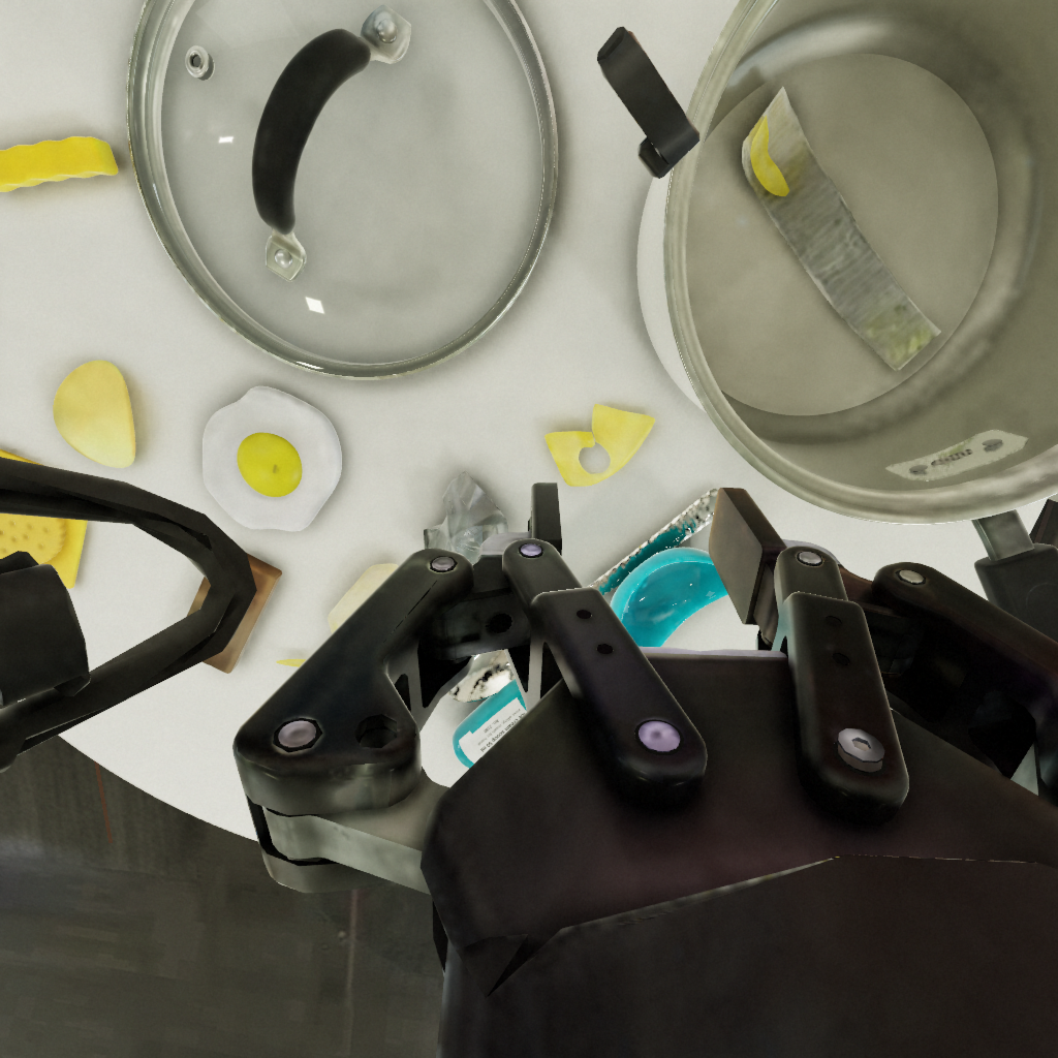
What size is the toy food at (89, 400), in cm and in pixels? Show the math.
True size ≈ 4.7 cm
Endpoints: (84, 363), (100, 463)
Size in pixels = √((100 - 84)² + (463 - 363)²) = 101 px
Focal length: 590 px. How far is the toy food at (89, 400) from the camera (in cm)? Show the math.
Depth = focal length · true size / size in pixels = 590 · 4.7 / 101 = 27.5 cm
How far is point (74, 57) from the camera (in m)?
0.23
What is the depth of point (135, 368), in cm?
27.4
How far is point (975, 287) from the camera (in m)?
0.25
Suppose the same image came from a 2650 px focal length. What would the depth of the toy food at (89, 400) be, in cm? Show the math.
Depth = focal length · true size / size in pixels = 2650 · 4.7 / 101 = 123.3 cm
